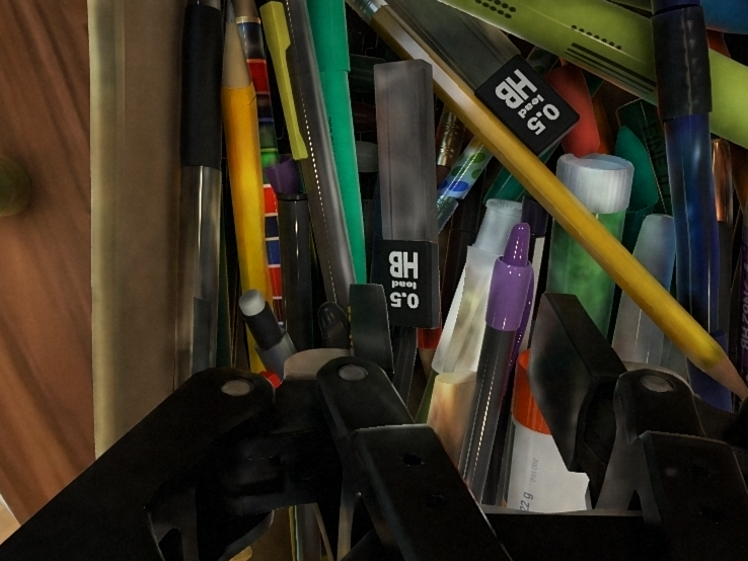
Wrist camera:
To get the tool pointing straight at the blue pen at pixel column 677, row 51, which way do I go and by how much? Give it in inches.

Right 2.1 in and up 2.0 in

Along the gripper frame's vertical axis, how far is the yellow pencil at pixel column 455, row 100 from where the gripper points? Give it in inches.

Up 1.4 in

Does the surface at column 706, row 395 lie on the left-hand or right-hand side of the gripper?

Right

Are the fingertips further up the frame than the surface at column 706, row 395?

Yes

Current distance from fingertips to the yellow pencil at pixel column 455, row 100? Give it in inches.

2.9 in

